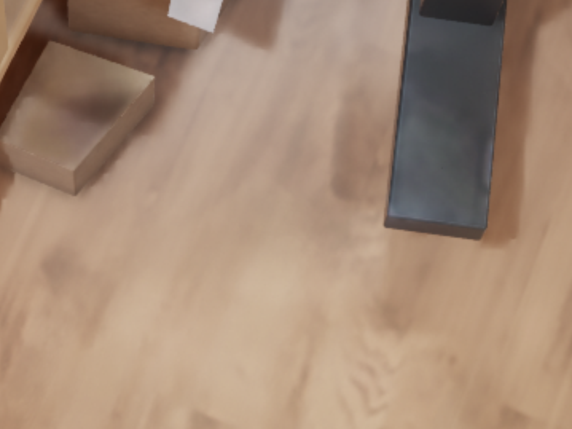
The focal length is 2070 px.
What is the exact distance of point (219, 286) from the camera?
1658mm

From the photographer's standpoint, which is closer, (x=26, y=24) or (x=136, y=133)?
(x=26, y=24)

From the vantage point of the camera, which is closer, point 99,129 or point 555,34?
point 99,129

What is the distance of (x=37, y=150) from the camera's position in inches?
63.80

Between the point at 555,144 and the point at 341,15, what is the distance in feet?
0.69

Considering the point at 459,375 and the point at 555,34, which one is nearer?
the point at 459,375

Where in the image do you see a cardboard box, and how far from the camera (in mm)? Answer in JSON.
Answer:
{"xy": [51, 131], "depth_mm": 1627}

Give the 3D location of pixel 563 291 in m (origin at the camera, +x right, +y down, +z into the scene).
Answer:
(0.225, 0.062, 1.681)

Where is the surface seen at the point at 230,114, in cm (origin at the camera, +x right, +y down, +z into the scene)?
(-4.6, -8.3, 170.9)

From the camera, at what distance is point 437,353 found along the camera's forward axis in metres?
1.65

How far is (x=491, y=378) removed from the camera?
165.1 centimetres

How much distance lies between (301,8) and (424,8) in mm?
143

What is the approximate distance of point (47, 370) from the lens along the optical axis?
1.62 metres

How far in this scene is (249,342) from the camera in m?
1.64

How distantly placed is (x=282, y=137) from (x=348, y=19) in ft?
0.40

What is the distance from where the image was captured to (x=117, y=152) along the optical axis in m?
1.69

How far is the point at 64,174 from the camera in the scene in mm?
1633

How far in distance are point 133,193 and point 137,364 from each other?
144 mm
